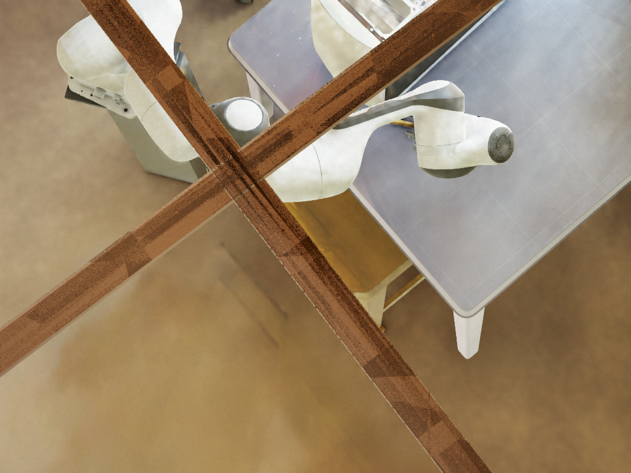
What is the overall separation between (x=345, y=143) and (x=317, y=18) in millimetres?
258

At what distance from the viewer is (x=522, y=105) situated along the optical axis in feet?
14.366

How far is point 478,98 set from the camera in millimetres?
4386

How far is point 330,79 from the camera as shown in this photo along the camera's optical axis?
4.410 meters

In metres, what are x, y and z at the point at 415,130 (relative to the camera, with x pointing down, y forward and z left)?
(-0.201, 4.065, -0.190)

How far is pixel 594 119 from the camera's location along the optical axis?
4.366 metres

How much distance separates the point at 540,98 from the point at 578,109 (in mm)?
81

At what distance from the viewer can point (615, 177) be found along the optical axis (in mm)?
4342

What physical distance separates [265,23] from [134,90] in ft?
1.704

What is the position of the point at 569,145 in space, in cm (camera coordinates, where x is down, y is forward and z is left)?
(-18.6, 435.9, -51.5)

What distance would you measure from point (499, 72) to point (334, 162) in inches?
22.76

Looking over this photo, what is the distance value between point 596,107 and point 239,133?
2.784 ft

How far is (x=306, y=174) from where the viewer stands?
395.5cm

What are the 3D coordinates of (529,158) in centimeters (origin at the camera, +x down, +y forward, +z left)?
(-15.8, 435.8, -43.5)

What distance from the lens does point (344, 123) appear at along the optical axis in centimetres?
399.2

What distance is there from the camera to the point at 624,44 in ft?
14.405

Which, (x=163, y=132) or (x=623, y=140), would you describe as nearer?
(x=163, y=132)

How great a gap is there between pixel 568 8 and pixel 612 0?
0.093 m

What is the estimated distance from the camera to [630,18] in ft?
14.435

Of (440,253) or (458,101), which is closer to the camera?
(458,101)

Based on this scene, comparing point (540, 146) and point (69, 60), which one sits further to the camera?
point (540, 146)
